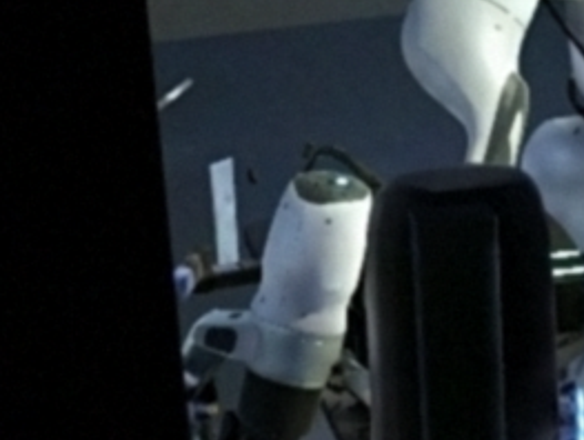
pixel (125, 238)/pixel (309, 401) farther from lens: pixel (309, 401)
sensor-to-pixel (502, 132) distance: 2.15 m
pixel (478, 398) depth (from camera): 1.48 m
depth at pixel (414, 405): 1.51 m
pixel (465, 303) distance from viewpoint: 1.46 m
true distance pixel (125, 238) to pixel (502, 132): 0.81 m
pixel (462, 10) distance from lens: 2.18 m
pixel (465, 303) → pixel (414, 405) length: 0.09 m
